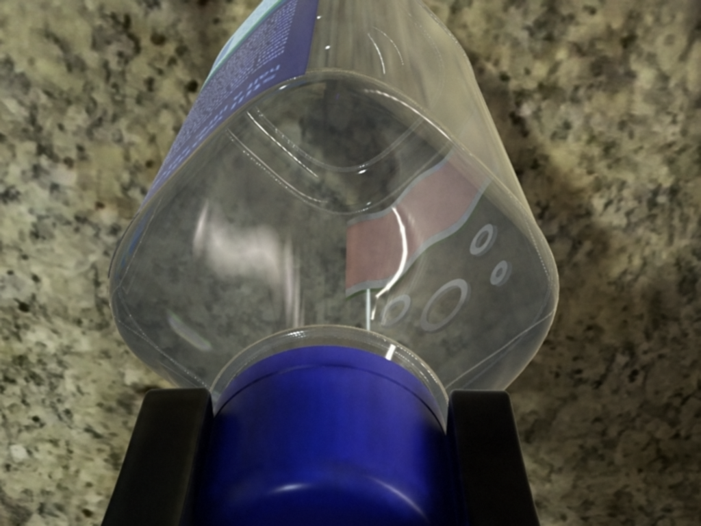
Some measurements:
When the spot at pixel (48, 293) and the spot at pixel (90, 512) are compared by camera distance, the farther is the spot at pixel (90, 512).
Given the spot at pixel (649, 524) and the spot at pixel (658, 276), the farther one from the lens is the spot at pixel (649, 524).
The estimated distance from the spot at pixel (6, 336) to the spot at pixel (349, 369) is 306 millimeters.
The camera sees the spot at pixel (12, 403) at a depth of 380 millimeters.
Measured point to point, the spot at pixel (649, 524) and the spot at pixel (90, 512) are 278 millimeters apart.
The distance from the camera to the spot at pixel (349, 369) is 96 millimeters.
Measured in 3D, the distance from the spot at pixel (658, 276) to the spot at pixel (12, 403) is 290 millimeters.
From the look of it, the spot at pixel (6, 336) is 362 millimeters from the camera.
